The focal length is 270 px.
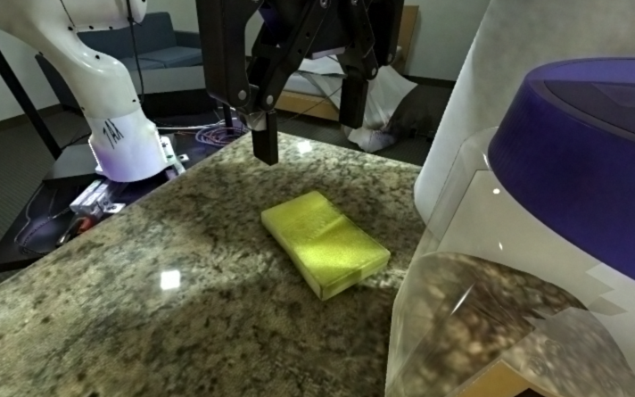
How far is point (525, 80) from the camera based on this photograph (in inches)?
3.88

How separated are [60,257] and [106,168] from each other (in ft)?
1.448

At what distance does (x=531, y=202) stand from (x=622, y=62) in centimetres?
7.9

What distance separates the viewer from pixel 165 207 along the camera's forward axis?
302mm

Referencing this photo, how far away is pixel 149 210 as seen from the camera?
0.296 metres

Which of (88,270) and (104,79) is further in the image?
(104,79)

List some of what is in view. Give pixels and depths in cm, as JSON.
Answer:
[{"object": "yellow green sponge", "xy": [309, 231], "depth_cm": 25.8}]

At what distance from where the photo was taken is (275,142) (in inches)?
7.27

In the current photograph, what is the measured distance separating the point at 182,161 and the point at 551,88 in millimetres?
849

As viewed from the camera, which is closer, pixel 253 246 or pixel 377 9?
pixel 377 9

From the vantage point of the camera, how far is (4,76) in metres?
0.601

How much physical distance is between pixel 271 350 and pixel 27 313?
0.201 meters

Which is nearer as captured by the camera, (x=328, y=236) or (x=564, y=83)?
(x=564, y=83)

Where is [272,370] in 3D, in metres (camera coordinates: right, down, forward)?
(-0.033, 0.118, 0.173)

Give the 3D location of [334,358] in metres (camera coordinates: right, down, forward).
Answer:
(0.009, 0.113, 0.184)

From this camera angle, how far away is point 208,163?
38.4 centimetres

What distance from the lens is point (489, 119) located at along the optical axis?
215mm

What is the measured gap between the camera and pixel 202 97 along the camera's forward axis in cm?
111.7
